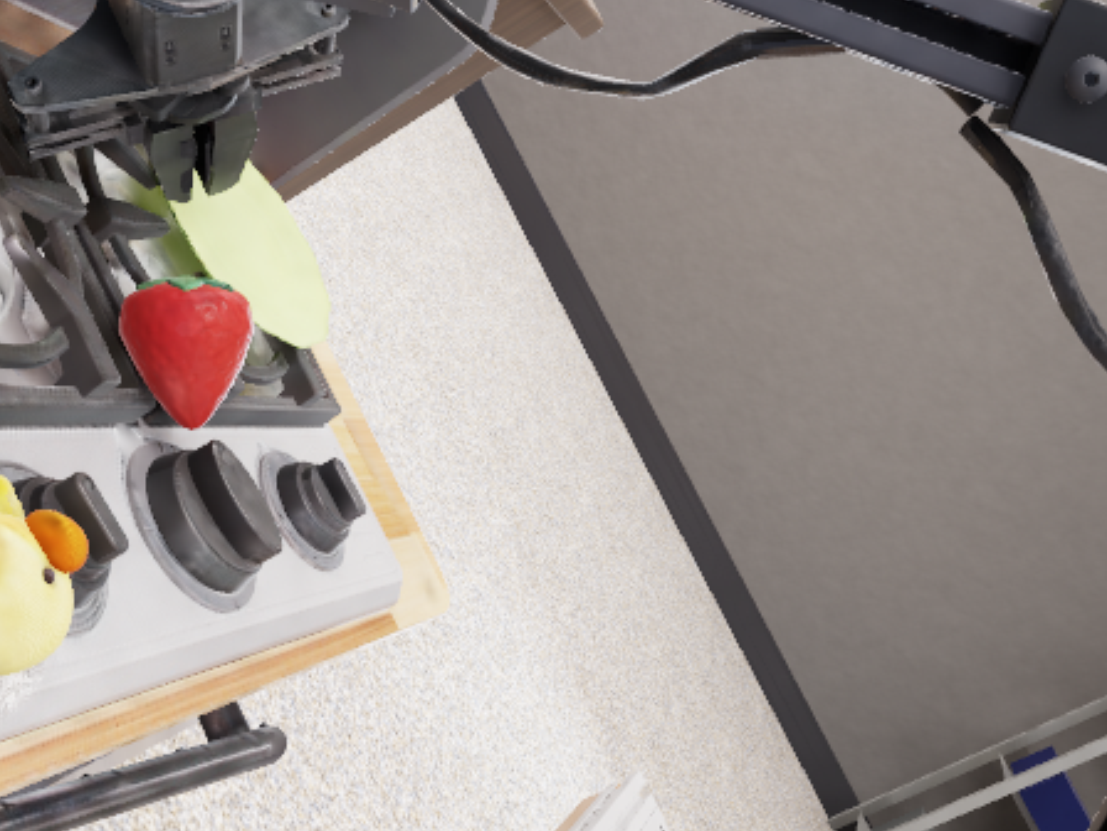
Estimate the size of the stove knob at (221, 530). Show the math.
True span: about 4.5 cm
Endpoints: (170, 452), (252, 576)
Span in the image = sqrt((252 - 170)^2 + (576 - 452)^2) = 149 px
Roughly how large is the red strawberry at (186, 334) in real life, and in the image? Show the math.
True span: about 4.0 cm
Endpoints: (138, 286), (234, 383)
Span in the image = sqrt((234 - 138)^2 + (383 - 286)^2) = 136 px
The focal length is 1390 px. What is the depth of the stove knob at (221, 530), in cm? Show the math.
Distance = focal length * true span / span in the image = 1390 * 4.5 / 149 = 42.0 cm
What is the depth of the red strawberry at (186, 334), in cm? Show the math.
Distance = focal length * true span / span in the image = 1390 * 4.0 / 136 = 40.9 cm
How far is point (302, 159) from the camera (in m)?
0.594
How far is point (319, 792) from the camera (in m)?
1.535
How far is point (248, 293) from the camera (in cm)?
50.2
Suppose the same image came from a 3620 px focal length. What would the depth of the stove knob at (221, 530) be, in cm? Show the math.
Distance = focal length * true span / span in the image = 3620 * 4.5 / 149 = 109.3 cm
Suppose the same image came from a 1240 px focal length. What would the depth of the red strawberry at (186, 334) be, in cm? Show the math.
Distance = focal length * true span / span in the image = 1240 * 4.0 / 136 = 36.5 cm
